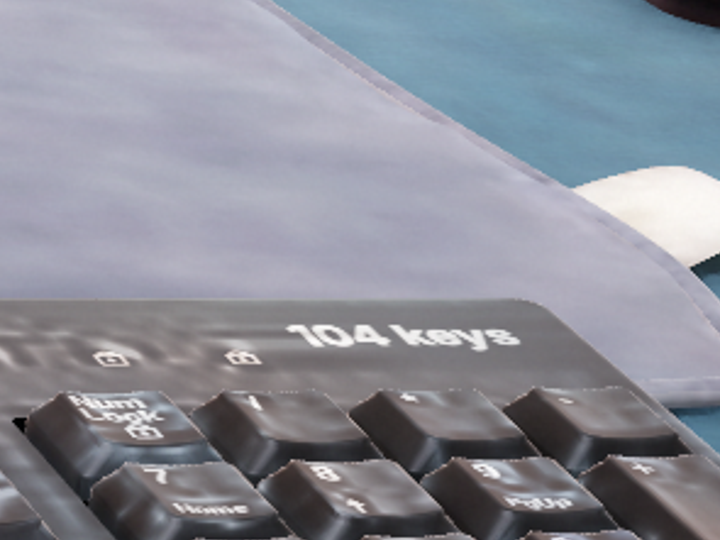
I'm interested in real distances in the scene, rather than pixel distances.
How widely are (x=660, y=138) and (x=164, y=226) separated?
114mm

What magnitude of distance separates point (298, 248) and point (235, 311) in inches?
3.39

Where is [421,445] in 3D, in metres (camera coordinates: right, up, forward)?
(0.007, -0.019, 0.540)

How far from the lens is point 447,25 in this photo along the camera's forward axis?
798 millimetres

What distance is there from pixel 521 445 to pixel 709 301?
12.6cm

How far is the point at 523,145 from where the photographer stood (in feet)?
2.423

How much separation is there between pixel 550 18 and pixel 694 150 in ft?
0.227

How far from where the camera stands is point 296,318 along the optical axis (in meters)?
0.580

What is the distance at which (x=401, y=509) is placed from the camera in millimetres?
520

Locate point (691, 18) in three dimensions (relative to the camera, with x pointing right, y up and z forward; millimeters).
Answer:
(55, 41, 822)

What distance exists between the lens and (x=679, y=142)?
753 millimetres

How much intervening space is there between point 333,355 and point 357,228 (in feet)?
0.354

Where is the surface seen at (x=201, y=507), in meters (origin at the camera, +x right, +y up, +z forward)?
(-0.016, -0.024, 0.512)

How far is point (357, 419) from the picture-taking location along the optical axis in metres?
0.550

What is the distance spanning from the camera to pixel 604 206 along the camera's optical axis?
2.314ft

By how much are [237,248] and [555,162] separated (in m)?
0.085

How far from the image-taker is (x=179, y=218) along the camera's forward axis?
66.9cm

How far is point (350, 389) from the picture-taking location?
0.562 meters
